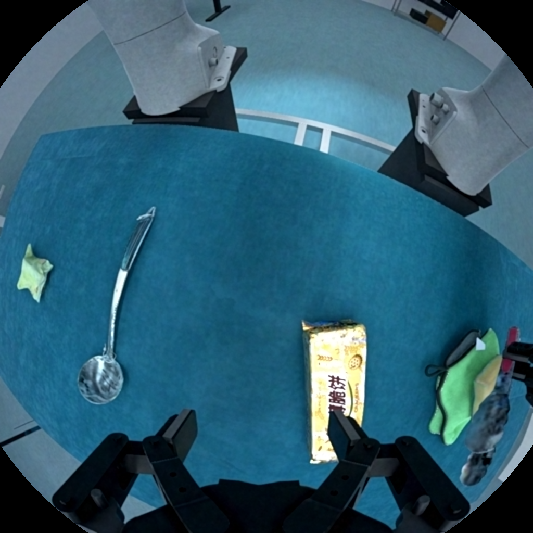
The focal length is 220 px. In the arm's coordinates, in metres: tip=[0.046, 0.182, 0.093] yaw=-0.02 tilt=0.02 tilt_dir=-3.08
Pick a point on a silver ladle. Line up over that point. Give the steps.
Silver ladle: pixel (101, 378)
Spot straight below the gripper: (265, 368)
Error right in the picture ≈ -0.227 m
Error up in the picture ≈ -0.041 m
Picture right, in the arm's axes = (cos(yaw), sin(yaw)) = (cos(-0.02), sin(-0.02)) = (1.000, -0.020)
Picture up, in the arm's axes = (-sin(yaw), cos(yaw)) = (0.020, 1.000)
Move = error right × picture right + error up × picture up = -0.227 × (1.000, -0.020) + (-0.041) × (0.020, 1.000) = (-0.228, -0.036) m
Target = tip + move = (0.046, 0.182) + (-0.228, -0.036) = (-0.182, 0.146) m
Length of the move = √((-0.228)² + (-0.036)²) = 0.231 m
Lined up before the move (within 0.02 m)? 0.231 ≥ 0.02, so no
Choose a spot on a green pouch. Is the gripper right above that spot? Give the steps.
Green pouch: pixel (450, 408)
Spot straight below the gripper: (265, 368)
Error right in the picture ≈ 0.271 m
Error up in the picture ≈ -0.099 m
Picture right, in the arm's axes = (cos(yaw), sin(yaw)) = (cos(-0.02), sin(-0.02)) = (1.000, -0.020)
Picture up, in the arm's axes = (-sin(yaw), cos(yaw)) = (0.020, 1.000)
Move = error right × picture right + error up × picture up = 0.271 × (1.000, -0.020) + (-0.099) × (0.020, 1.000) = (0.269, -0.104) m
Target = tip + move = (0.046, 0.182) + (0.269, -0.104) = (0.315, 0.078) m
Length of the move = √(0.269² + (-0.104)²) = 0.288 m
Lined up (within 0.02 m)? 0.288 ≥ 0.02, so no
